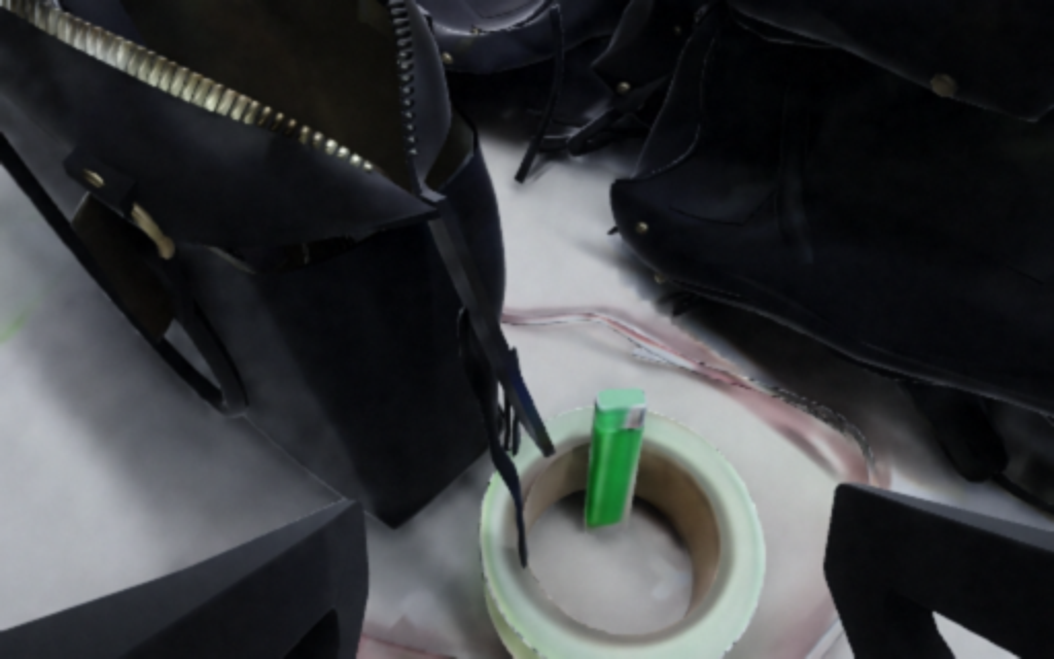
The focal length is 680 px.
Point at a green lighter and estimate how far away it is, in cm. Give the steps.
Location: (622, 466)
Opposite edges: (588, 459), (637, 465)
Span in the image = √((637 − 588)² + (465 − 459)²) = 49 px
Actual span ≈ 2.1 cm
Depth = focal length × actual span ÷ span in the image = 680 × 2.1 ÷ 49 = 29.1 cm
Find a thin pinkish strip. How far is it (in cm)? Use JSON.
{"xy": [659, 351], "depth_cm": 37.5}
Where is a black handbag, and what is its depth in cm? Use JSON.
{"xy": [379, 311], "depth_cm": 20.5}
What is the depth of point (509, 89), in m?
0.522
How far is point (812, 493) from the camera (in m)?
0.335
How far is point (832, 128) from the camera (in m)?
0.321
